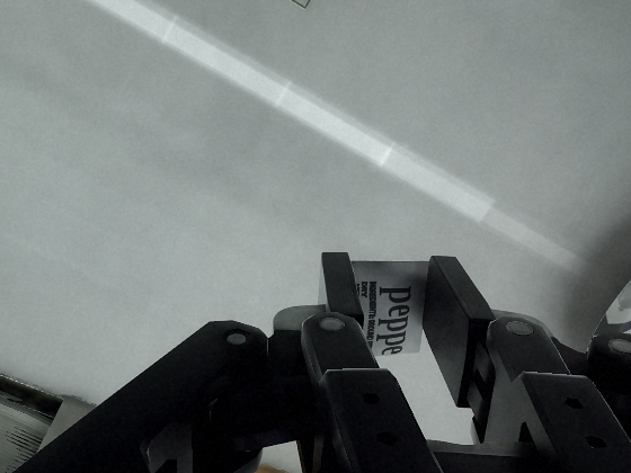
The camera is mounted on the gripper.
I'd like the distance from the camera to pixel x=411, y=269. Roughly is fine.
=> 17 centimeters
Pixel x=558, y=346 closer than pixel x=568, y=376?
=> no
Which would the camera see as farther away: pixel x=127, y=211 or pixel x=507, y=318?
=> pixel x=127, y=211
Could you work out the distance between pixel x=558, y=346 and pixel x=620, y=318? Roughly is fine.
=> 11 centimeters
